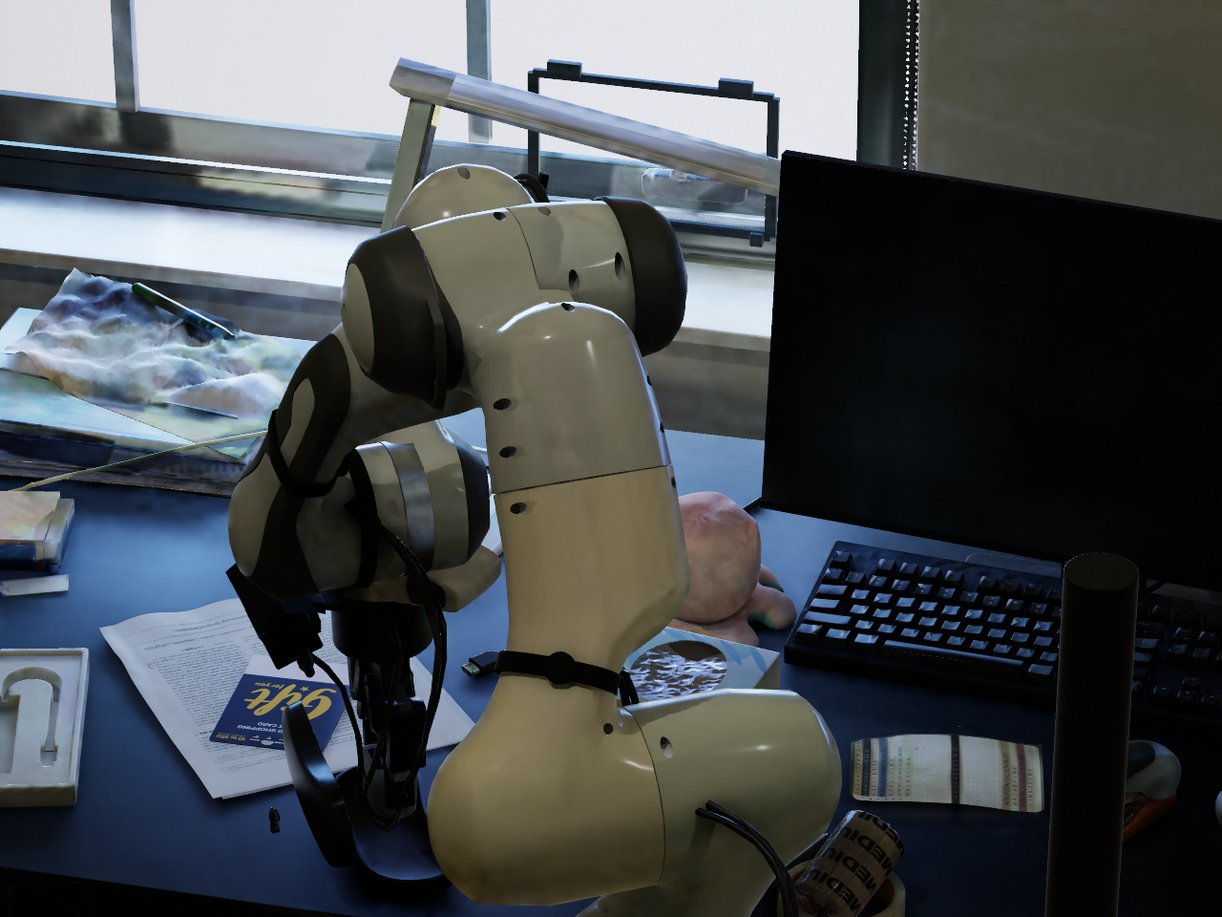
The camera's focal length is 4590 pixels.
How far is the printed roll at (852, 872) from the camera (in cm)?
334.4
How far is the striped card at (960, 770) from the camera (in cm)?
354.4
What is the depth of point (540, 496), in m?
2.736
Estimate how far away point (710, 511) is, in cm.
369.9
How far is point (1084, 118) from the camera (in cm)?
394.1
